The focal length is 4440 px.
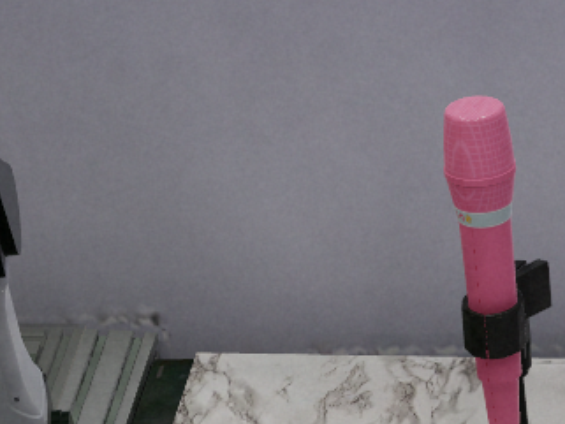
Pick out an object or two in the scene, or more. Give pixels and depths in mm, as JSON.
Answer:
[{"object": "pink microphone", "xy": [477, 129], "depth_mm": 2891}]

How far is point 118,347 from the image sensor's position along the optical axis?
3575mm

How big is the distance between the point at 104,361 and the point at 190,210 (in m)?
0.146

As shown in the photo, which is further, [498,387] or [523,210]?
[523,210]

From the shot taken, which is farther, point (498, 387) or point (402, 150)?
point (402, 150)

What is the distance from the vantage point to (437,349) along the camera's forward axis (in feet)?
11.604

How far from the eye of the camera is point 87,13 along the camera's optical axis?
11.293 ft

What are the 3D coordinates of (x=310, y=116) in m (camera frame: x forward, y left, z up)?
(3.454, -0.022, 0.074)

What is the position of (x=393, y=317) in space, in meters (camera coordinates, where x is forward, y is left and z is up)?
(3.529, -0.088, -0.084)

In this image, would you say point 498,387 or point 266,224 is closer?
point 498,387

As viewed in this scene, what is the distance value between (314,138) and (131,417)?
26.5 cm

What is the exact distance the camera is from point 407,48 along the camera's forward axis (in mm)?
3408

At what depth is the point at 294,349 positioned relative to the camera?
3561 mm

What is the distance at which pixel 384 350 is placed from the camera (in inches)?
139.56

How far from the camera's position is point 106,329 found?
3600 millimetres

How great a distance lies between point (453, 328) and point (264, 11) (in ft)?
1.014

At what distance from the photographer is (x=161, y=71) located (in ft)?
11.344

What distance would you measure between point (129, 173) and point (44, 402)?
0.321 meters
